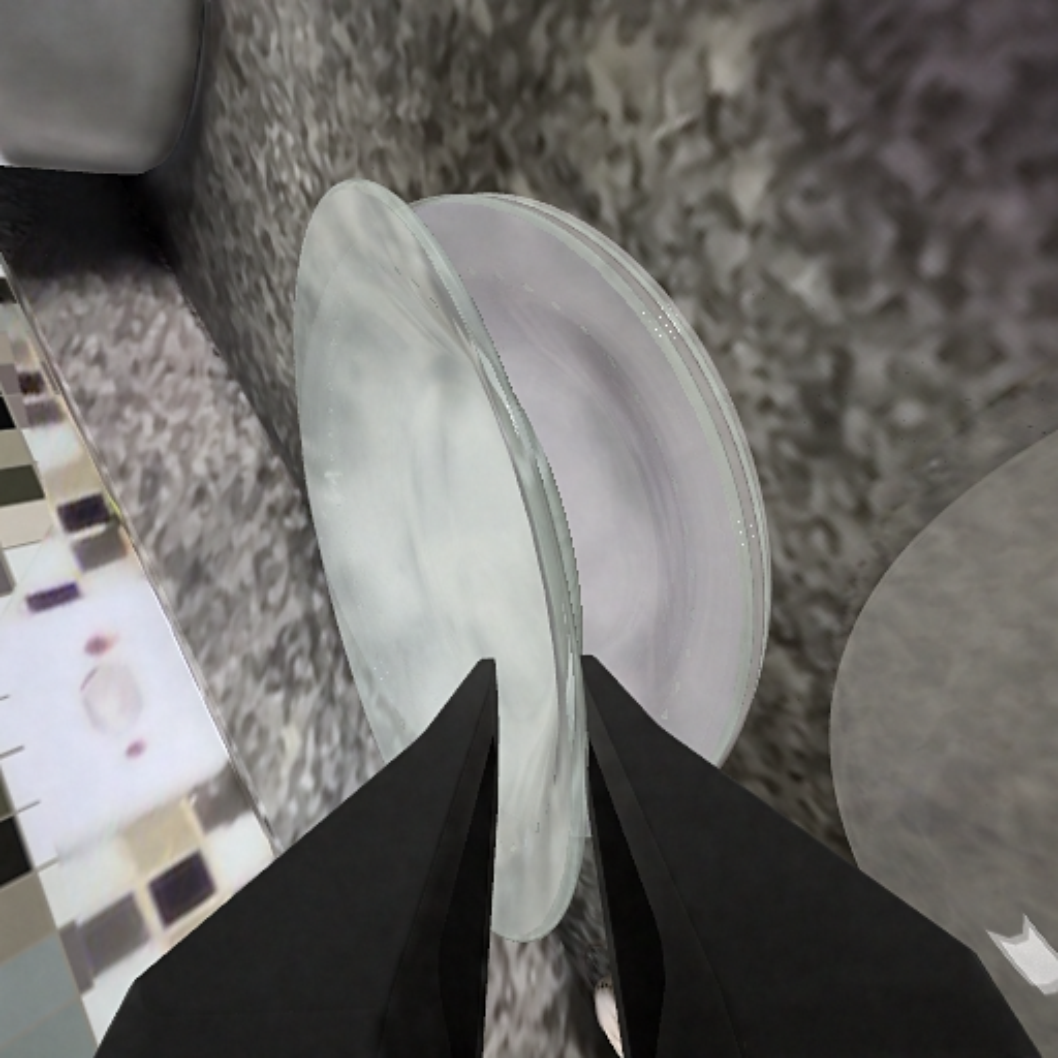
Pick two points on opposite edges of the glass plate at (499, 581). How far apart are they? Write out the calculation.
Actual size: about 18.3 cm
Edges: (353, 177), (543, 936)
Size in the image = sqrt((543 - 353)^2 + (936 - 177)^2) = 782 px
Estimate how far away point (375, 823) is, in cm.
5.8
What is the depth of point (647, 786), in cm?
6.4
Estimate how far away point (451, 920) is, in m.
0.086
